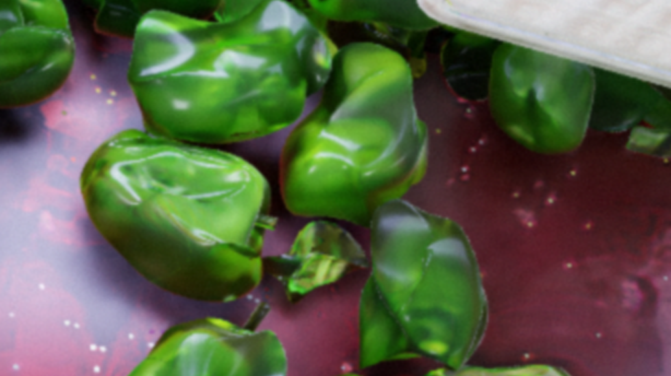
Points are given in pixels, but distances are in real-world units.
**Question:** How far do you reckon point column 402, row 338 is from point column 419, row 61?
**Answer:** approx. 0.25 m

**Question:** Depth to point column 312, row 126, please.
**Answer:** approx. 1.42 m

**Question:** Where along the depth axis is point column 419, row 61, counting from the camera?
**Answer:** approx. 1.52 m

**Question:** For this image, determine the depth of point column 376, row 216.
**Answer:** approx. 1.38 m

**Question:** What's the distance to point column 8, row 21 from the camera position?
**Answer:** approx. 1.35 m

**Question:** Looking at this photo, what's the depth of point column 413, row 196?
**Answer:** approx. 1.48 m

